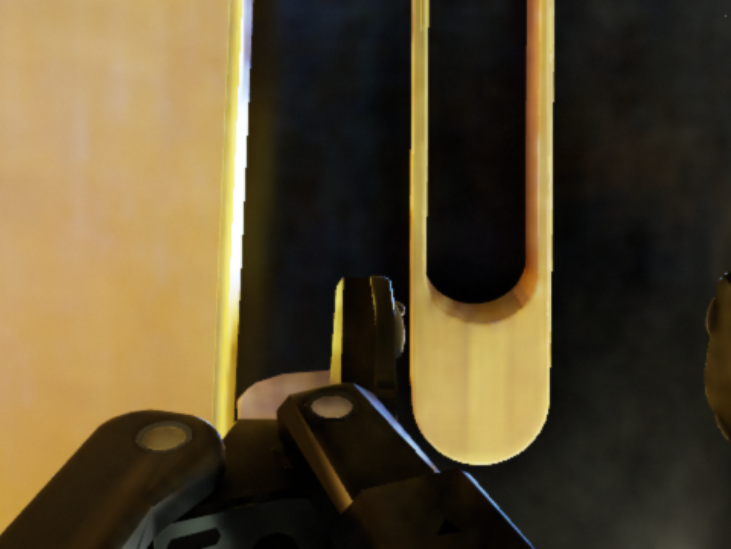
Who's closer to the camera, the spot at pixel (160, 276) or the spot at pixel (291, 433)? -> The spot at pixel (291, 433), by the look of it.
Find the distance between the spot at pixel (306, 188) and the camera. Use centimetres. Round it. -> I'd say 21 cm.
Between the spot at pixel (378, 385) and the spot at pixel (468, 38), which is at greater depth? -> I'd go with the spot at pixel (468, 38).
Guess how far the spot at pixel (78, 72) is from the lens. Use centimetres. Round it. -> Around 19 cm.
